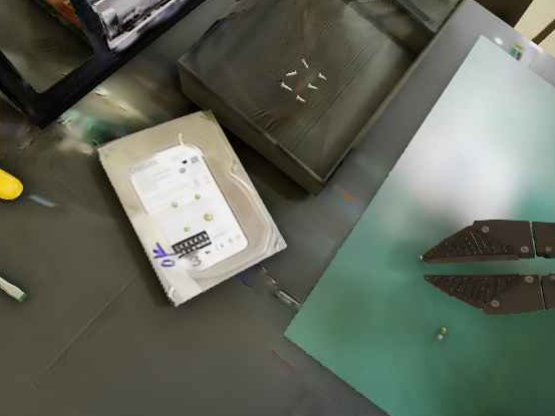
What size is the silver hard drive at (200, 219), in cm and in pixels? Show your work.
Actual size ≈ 13.9 cm
Opposite edges: (154, 126), (230, 277)
Size in the image = √((230 − 154)² + (277 − 126)²) = 169 px
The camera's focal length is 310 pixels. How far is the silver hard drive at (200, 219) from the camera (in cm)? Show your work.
Distance from the camera = focal length × actual size ÷ size in the image = 310 × 13.9 ÷ 169 = 25.5 cm
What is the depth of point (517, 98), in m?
0.38
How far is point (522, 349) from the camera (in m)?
0.29
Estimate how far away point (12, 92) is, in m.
0.22
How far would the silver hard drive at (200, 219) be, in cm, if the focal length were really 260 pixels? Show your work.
Distance from the camera = focal length × actual size ÷ size in the image = 260 × 13.9 ÷ 169 = 21.4 cm
